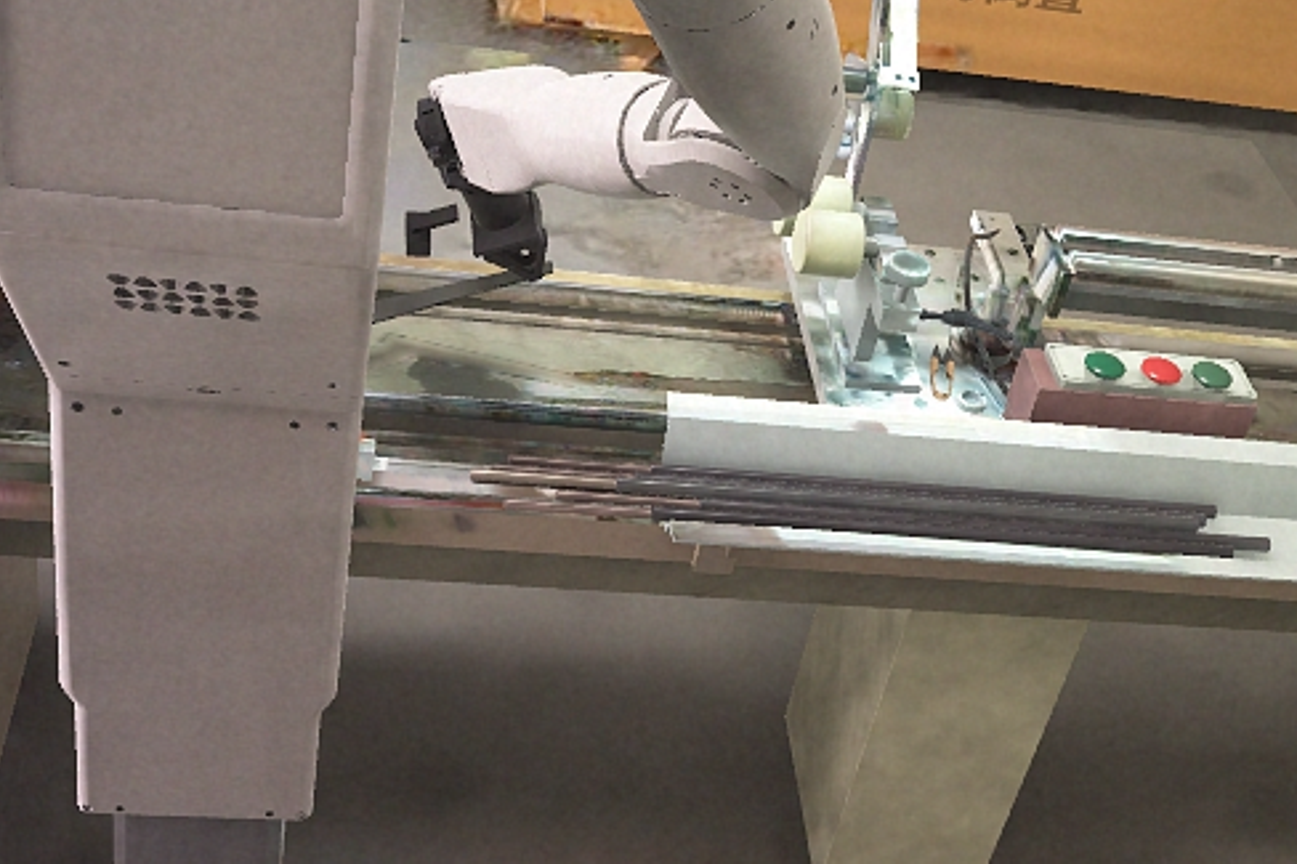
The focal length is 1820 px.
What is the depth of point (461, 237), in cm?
342.1
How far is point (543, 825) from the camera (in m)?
2.351
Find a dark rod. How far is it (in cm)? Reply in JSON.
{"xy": [1141, 525], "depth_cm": 179.4}
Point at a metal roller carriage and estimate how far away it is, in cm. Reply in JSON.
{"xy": [990, 296], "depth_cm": 197.6}
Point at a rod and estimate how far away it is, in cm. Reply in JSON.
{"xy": [580, 509], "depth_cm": 166.9}
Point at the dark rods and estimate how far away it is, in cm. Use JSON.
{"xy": [1064, 498], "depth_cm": 181.7}
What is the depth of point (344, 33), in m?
0.790
